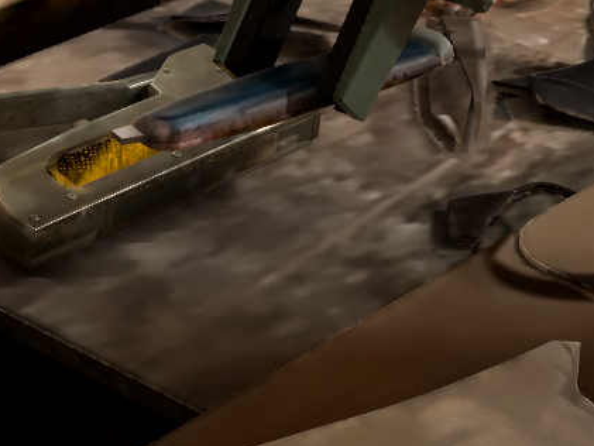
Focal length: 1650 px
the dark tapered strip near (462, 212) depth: 651 mm
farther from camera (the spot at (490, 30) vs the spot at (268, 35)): The spot at (490, 30)
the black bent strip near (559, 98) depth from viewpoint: 742 mm
